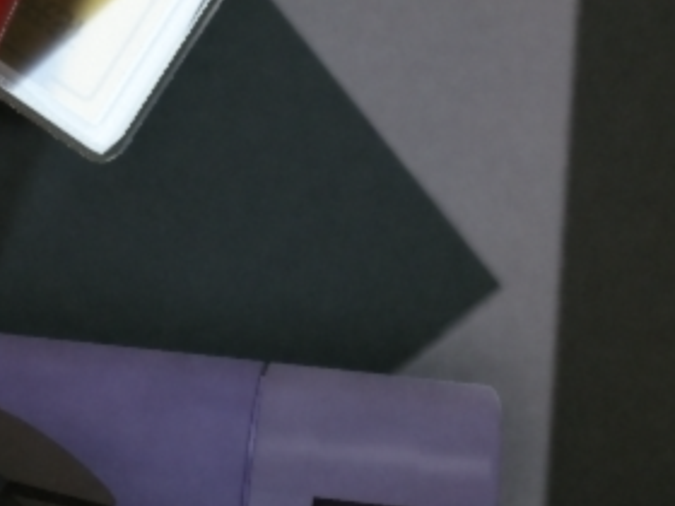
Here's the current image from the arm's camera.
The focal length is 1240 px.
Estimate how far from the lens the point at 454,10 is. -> around 13.2 centimeters
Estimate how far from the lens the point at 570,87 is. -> around 13.4 centimeters
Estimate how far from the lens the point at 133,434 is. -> around 12.1 centimeters
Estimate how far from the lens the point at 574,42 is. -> around 13.3 centimeters
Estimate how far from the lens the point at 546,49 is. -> around 13.3 centimeters
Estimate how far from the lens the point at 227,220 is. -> around 13.8 centimeters
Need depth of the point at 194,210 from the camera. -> around 13.8 centimeters
